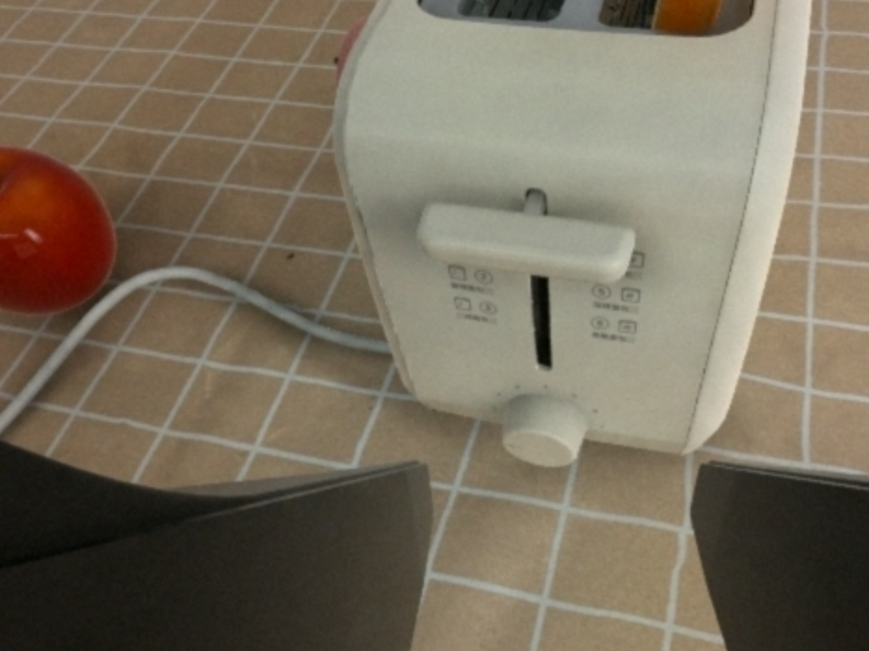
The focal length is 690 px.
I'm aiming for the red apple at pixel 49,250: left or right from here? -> Going by the photo, left.
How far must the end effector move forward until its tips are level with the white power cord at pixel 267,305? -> Close to 22 centimetres.
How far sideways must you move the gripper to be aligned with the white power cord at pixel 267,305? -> Just about 13 centimetres left.
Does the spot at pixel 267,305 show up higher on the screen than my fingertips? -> Yes.
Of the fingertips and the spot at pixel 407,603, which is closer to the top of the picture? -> The fingertips are nearer the top of the picture than the spot at pixel 407,603.
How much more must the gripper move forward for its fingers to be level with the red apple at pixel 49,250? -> 22 centimetres.
